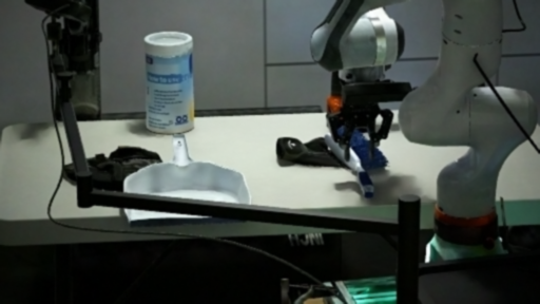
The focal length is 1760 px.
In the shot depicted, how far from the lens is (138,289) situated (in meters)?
4.800

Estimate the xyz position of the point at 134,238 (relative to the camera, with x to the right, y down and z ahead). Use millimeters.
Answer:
(-270, 171, 3497)

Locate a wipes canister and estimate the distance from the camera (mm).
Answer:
(165, 76), 3900 mm

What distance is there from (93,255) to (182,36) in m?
1.012

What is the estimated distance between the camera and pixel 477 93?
10.593 feet

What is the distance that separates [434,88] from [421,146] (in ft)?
2.207

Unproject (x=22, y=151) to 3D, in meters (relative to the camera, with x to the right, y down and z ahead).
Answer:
(-0.541, -0.001, 3.842)

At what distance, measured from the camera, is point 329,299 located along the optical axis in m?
3.354

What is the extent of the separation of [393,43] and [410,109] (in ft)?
0.849

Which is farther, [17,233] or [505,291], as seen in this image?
[17,233]

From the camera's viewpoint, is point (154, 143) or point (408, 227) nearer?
point (408, 227)

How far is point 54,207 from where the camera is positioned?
3.521 m

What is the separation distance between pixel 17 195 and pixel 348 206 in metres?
0.676

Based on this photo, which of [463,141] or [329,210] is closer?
[463,141]

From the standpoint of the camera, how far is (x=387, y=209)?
3.528m

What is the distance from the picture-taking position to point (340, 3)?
3.349 meters

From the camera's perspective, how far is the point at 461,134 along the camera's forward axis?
10.568 ft

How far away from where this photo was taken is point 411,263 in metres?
2.688
